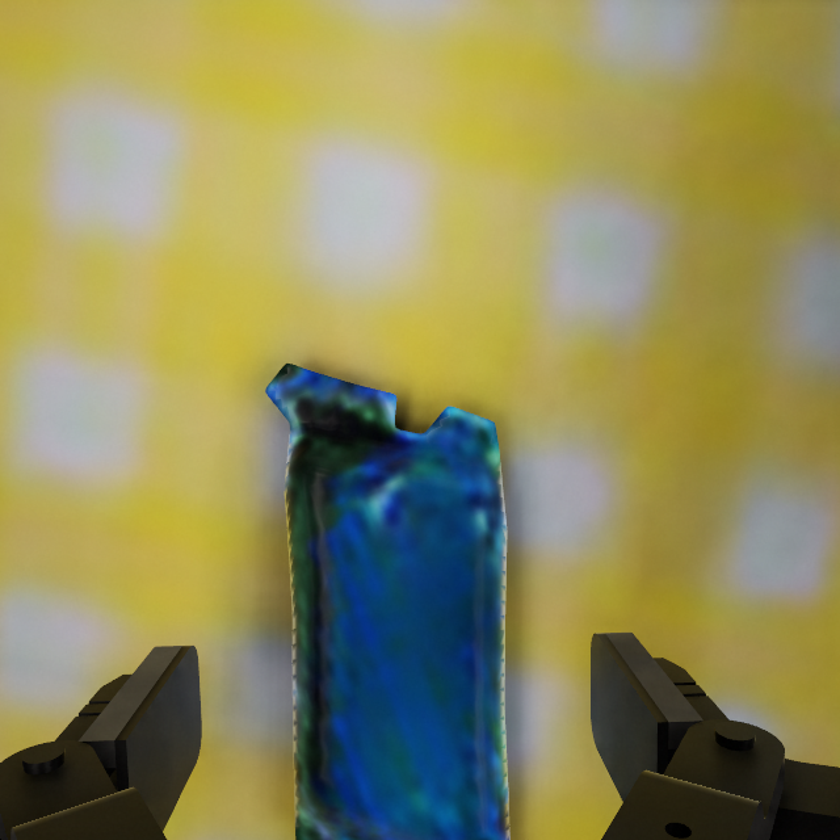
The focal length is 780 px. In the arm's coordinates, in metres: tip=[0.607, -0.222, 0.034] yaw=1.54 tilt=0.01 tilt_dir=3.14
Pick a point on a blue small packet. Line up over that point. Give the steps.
Blue small packet: at (381, 554)
Spot straight below the gripper: (396, 668)
Offset right in the picture: about -0.003 m
Offset up in the picture: about 0.023 m
Picture right, in the arm's axes = (cos(yaw), sin(yaw)) = (cos(1.54), sin(1.54)) = (0.031, 1.000)
Picture up, in the arm's axes = (-sin(yaw), cos(yaw)) = (-1.000, 0.031)
Move = offset right * picture right + offset up * picture up = -0.003 * (0.031, 1.000) + 0.023 * (-1.000, 0.031) = (-0.023, -0.002) m
New position = tip + move = (0.607, -0.222) + (-0.023, -0.002) = (0.584, -0.224) m
Distance to move = sqrt((-0.023)^2 + (-0.002)^2) = 0.023 m
Already lined up (within 0.02 m)? 0.023 >= 0.02, so no
